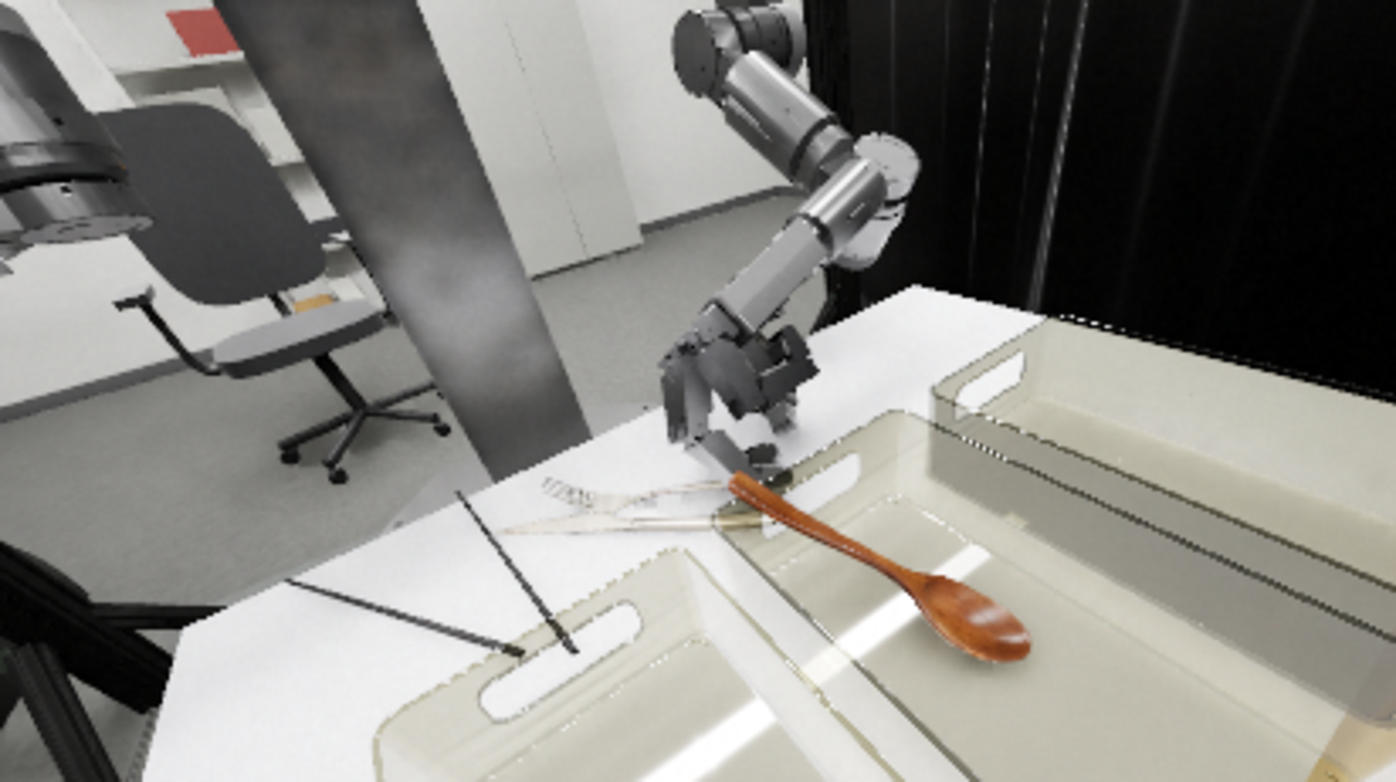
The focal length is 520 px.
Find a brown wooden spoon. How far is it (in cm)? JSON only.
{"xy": [991, 624], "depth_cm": 29.2}
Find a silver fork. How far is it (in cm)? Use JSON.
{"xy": [706, 485], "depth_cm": 42.3}
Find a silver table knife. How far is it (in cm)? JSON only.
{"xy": [679, 526], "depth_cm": 39.0}
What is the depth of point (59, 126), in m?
0.29
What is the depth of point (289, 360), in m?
1.61
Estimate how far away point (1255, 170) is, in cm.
102.4
